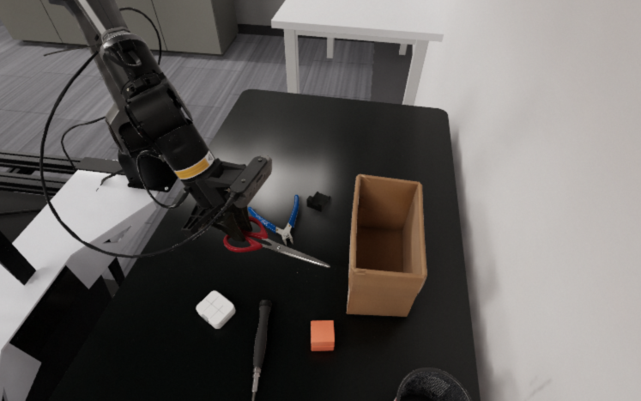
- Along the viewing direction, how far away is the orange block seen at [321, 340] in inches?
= 20.6
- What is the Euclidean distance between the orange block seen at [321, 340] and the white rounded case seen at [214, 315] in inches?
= 7.0
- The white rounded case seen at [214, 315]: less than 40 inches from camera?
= yes
